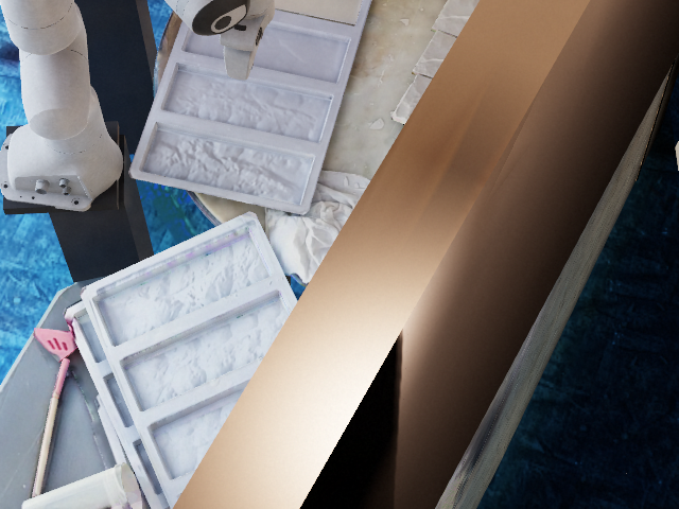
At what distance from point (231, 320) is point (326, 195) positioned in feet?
0.951

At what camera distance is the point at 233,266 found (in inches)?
118.86

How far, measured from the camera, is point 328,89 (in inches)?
123.91

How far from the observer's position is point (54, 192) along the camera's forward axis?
3055mm

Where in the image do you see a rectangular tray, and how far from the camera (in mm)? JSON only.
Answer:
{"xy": [202, 110], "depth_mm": 3142}

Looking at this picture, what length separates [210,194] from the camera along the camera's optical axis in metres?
3.046

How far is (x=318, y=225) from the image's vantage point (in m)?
3.006

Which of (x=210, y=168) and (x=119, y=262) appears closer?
(x=210, y=168)

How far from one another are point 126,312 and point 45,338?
0.521 ft

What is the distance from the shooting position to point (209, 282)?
3.010m

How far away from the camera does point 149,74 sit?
370.8 cm

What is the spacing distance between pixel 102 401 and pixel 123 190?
15.49 inches

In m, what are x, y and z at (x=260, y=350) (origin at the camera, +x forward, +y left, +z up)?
(2.946, 0.136, -0.165)

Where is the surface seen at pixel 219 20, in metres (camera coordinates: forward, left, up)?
(2.848, 0.200, 0.389)

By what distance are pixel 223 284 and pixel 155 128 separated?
33.1cm

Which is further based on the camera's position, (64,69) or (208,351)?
(208,351)

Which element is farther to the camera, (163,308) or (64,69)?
(163,308)

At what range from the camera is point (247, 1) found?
9.399 ft

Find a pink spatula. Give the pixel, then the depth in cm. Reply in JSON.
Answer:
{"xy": [57, 345], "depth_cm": 302.1}
